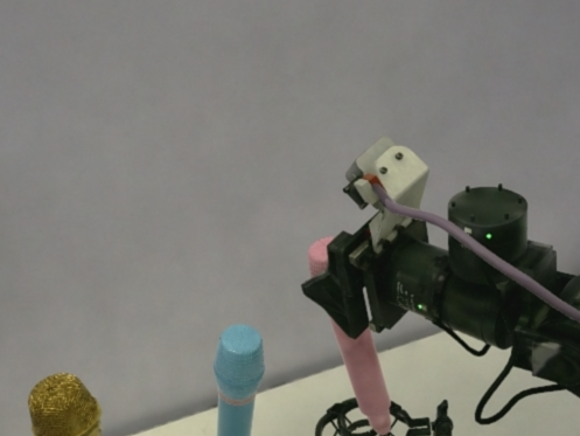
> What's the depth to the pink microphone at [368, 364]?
~89.6 cm
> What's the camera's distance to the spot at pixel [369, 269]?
~74.6 cm
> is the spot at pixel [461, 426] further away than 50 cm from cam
yes
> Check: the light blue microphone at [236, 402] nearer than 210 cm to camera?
yes
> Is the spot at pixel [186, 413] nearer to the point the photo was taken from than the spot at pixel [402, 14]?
no
